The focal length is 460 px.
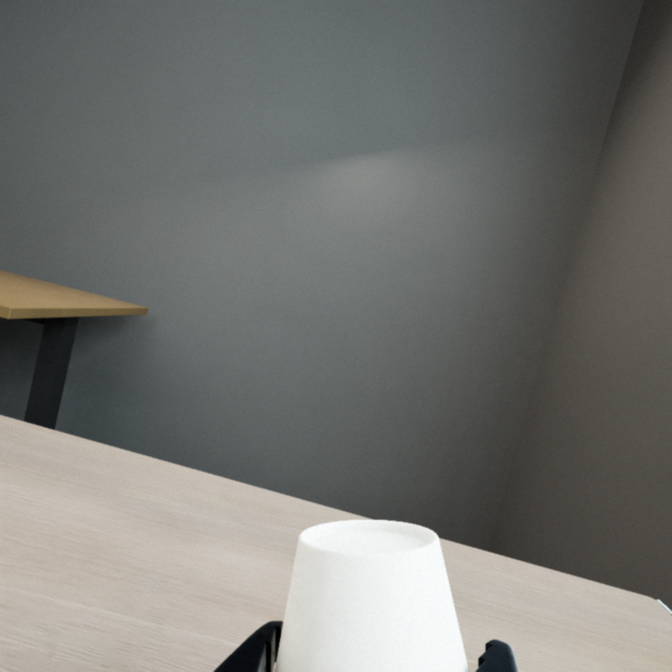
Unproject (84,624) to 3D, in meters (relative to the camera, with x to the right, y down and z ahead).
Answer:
(-0.123, 0.141, 0.227)

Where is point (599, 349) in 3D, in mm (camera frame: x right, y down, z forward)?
(862, 44, 1517)

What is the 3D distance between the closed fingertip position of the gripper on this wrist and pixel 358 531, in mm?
33

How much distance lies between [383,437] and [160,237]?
1243 mm

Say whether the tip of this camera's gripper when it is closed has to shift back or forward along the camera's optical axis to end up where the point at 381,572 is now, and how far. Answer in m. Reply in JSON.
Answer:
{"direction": "back", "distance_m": 0.035}

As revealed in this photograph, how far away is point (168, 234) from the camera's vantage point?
6.286 feet

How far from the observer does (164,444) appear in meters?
1.970

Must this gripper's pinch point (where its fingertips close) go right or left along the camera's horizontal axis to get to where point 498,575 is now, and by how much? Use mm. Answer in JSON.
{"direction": "right", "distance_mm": 136}

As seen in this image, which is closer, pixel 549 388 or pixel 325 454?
pixel 549 388

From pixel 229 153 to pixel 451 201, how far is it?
92.2 cm

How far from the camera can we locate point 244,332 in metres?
1.935

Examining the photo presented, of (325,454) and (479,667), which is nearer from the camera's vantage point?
(479,667)

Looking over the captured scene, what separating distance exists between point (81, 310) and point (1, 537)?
4.002 ft

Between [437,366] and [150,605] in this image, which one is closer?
[150,605]

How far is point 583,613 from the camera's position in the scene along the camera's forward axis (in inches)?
13.99

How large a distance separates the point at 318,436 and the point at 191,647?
5.729ft

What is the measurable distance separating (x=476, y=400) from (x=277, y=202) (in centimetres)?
115.8

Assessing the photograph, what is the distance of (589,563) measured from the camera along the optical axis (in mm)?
1302

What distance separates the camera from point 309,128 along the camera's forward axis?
1880 mm

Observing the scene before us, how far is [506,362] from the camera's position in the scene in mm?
1923

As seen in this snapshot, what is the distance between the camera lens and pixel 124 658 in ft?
0.702

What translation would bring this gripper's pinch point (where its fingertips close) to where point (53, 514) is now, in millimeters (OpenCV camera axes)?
(-186, 16, 145)

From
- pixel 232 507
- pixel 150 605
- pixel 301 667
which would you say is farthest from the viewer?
pixel 232 507

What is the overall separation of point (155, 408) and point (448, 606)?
200.1 centimetres

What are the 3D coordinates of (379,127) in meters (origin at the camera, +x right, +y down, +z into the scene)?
(0.175, -0.842, 1.875)

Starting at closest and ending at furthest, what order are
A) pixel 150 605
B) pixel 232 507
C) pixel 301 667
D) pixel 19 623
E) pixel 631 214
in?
pixel 301 667 → pixel 19 623 → pixel 150 605 → pixel 232 507 → pixel 631 214

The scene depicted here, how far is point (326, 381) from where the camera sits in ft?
6.369
